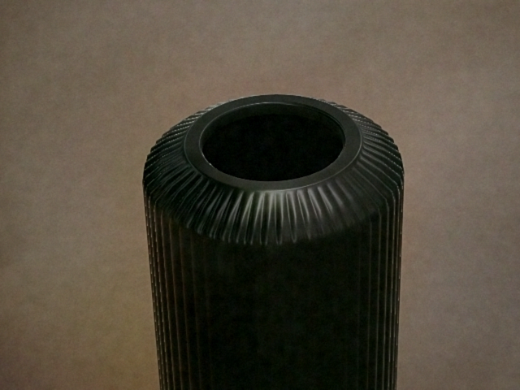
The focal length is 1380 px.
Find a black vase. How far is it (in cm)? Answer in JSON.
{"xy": [250, 222], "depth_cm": 44.8}
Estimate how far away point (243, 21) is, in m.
1.02
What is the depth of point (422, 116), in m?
0.90
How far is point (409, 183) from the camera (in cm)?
83.2
